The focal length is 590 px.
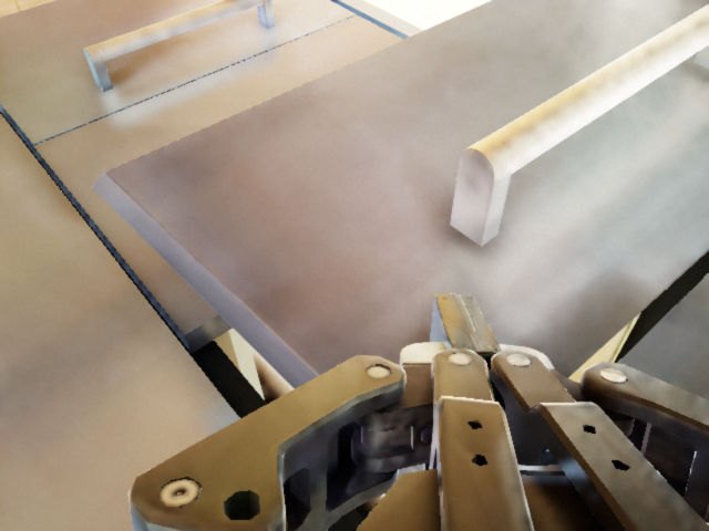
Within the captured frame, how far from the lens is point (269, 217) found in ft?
0.70

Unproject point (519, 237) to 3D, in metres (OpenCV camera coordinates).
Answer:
(0.058, -0.010, 0.207)

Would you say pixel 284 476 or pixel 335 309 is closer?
pixel 284 476

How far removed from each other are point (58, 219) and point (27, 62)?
22.5cm

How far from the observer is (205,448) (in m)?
0.10

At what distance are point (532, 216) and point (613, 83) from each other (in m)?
0.05

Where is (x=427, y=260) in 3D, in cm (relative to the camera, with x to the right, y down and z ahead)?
(2.5, -0.2, 20.0)

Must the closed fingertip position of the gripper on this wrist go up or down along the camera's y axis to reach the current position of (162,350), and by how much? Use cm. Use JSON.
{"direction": "down", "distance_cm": 2.6}

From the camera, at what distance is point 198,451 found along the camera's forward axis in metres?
0.09

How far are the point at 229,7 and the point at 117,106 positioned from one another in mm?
134

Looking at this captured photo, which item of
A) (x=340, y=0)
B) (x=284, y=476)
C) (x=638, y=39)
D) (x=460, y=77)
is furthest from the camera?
(x=340, y=0)

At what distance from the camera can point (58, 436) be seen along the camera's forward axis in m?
0.27

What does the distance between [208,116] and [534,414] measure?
401mm

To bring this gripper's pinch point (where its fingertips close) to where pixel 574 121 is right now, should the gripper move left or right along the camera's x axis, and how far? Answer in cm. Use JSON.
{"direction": "right", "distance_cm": 4.2}

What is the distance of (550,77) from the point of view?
27.1 cm

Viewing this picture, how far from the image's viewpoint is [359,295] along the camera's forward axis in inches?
7.50

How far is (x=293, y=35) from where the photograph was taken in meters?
0.54

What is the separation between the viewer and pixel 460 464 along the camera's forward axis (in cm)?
8.8

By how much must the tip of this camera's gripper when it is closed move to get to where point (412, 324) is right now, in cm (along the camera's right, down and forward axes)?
(-1.0, 0.1, 1.0)

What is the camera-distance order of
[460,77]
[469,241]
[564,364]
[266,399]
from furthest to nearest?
1. [266,399]
2. [460,77]
3. [469,241]
4. [564,364]

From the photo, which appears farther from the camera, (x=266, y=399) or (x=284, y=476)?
(x=266, y=399)

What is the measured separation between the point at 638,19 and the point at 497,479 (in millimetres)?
301

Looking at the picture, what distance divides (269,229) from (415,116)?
0.09m

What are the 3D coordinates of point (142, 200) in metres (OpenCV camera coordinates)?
(-0.079, -0.024, 0.218)

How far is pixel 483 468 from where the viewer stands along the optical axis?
3.44 inches

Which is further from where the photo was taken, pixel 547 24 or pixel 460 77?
pixel 547 24

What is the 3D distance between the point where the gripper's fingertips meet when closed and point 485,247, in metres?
0.04
